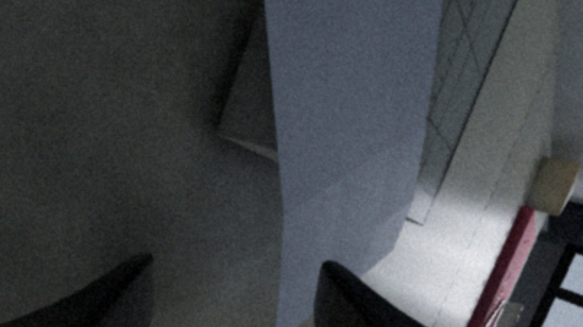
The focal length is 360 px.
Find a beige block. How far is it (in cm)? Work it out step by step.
Location: (551, 190)
Edge pixels: (543, 212), (562, 160)
Size in the image = √((562 − 543)² + (212 − 160)²) = 55 px
True size ≈ 12.8 cm
Depth = focal length × true size / size in the image = 360 × 12.8 / 55 = 83.8 cm
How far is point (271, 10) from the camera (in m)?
0.09
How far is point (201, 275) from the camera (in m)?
0.16
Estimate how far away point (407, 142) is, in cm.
17.3
